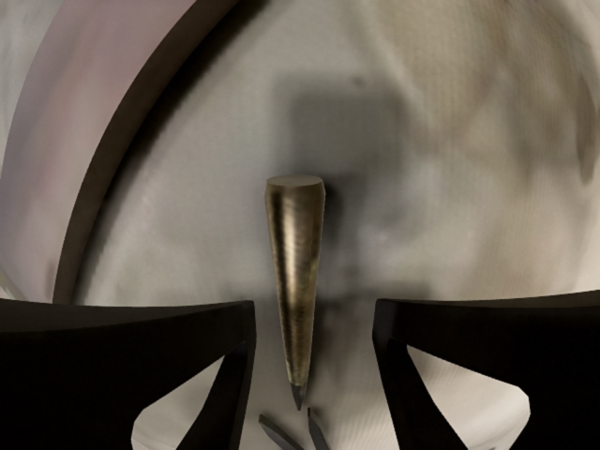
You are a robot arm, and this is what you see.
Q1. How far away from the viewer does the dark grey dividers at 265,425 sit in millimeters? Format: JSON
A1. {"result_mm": 122}

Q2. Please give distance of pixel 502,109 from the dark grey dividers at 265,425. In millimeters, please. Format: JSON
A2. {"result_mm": 196}

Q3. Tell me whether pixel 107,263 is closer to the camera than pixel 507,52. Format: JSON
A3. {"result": false}

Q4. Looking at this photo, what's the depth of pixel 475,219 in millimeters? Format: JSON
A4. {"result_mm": 89}

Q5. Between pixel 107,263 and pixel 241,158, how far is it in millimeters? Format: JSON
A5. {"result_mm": 79}

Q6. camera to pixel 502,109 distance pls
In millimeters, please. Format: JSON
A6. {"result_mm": 74}

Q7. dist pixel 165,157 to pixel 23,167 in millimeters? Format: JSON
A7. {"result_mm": 65}

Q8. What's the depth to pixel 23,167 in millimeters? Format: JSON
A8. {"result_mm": 60}

